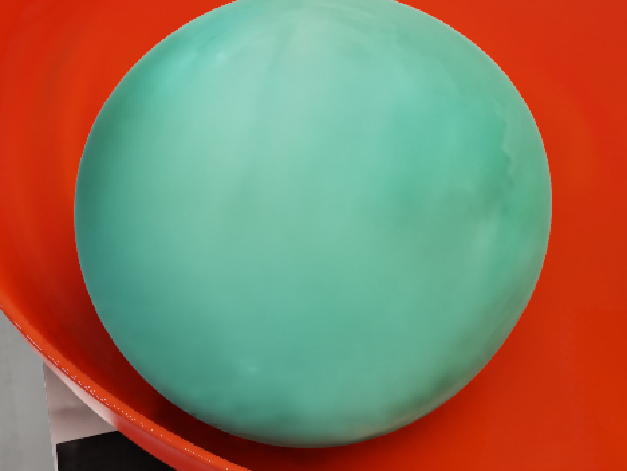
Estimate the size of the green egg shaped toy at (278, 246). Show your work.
Physical size ≈ 6.0 cm
Opposite edges: (146, 379), (478, 47)
Size in pixels = √((478 − 146)² + (379 − 47)²) = 470 px
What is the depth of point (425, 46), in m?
0.140
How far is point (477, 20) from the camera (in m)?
0.239
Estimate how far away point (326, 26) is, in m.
0.136
